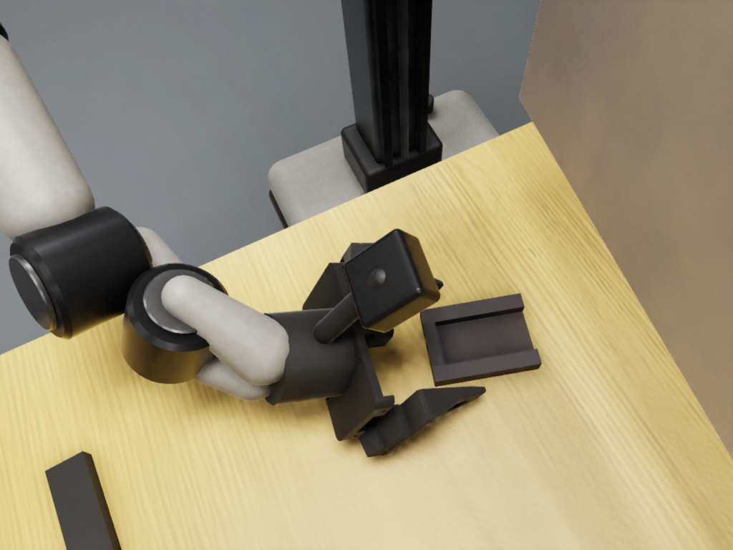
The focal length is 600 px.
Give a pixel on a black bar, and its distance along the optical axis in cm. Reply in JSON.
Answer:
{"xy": [90, 522], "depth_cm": 40.5}

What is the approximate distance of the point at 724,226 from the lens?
239 mm

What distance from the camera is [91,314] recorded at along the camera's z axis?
333 millimetres

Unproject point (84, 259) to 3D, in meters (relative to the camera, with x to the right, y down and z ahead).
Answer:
(-0.153, -0.008, 0.325)

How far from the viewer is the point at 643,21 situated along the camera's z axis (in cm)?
24.8

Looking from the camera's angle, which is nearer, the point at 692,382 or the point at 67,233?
the point at 692,382

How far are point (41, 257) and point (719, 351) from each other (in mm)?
333

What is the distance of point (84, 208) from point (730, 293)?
332mm

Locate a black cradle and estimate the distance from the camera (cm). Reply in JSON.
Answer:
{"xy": [487, 349], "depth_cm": 45.1}

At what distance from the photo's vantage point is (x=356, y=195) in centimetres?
117.2

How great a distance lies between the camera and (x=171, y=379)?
35.5 cm

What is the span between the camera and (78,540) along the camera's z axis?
0.40m

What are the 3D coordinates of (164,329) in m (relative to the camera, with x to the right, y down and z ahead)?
(-0.109, 0.029, 0.325)

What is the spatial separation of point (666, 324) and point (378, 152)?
2.666 ft

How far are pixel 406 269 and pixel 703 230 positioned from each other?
0.441ft

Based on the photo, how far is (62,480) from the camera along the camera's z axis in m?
0.42

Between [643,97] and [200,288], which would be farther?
[200,288]

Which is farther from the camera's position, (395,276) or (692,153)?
(395,276)

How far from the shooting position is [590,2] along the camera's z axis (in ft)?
0.92
